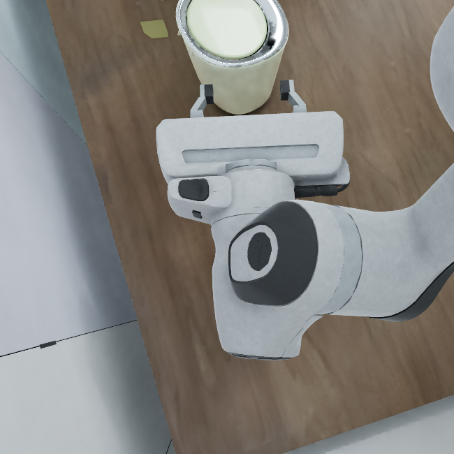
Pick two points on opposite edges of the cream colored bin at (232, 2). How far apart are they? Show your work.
Physical size ~ 12.1 cm
Edges: (192, 62), (286, 17)
Size in the image = sqrt((286 - 192)**2 + (62 - 17)**2) = 104 px
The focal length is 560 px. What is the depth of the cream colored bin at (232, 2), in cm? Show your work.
Distance from the camera = focal length * physical size / size in the image = 560 * 12.1 / 104 = 65.2 cm
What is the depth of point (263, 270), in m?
0.449
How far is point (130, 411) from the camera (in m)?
0.801
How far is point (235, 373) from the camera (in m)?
0.704
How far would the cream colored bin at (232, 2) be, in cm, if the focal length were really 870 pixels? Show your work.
Distance from the camera = focal length * physical size / size in the image = 870 * 12.1 / 104 = 101.2 cm
